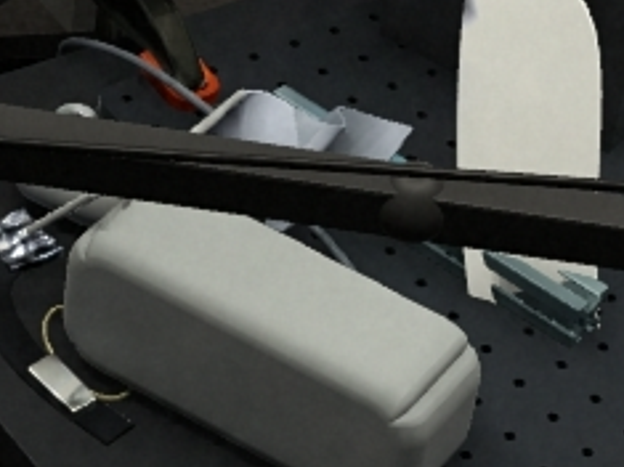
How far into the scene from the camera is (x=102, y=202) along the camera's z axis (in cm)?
144.3

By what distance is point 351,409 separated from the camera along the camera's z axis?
131.2cm

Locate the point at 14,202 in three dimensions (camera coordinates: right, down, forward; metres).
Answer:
(-0.141, -0.015, 1.479)

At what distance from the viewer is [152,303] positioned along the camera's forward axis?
4.417 ft

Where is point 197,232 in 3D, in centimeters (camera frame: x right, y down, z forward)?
(-5.0, -0.1, 135.9)

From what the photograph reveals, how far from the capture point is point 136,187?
1.095 meters

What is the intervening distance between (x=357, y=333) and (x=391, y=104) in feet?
0.836

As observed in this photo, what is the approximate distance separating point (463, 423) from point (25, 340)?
20.7 cm

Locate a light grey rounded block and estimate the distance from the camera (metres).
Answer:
[269,311], 1.326 metres

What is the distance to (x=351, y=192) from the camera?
1.086 m

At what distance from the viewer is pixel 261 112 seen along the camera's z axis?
1.455 m

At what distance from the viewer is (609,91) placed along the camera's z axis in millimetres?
1523

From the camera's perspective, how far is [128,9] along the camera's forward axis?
5.075 feet

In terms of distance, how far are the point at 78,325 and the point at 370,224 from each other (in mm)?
315
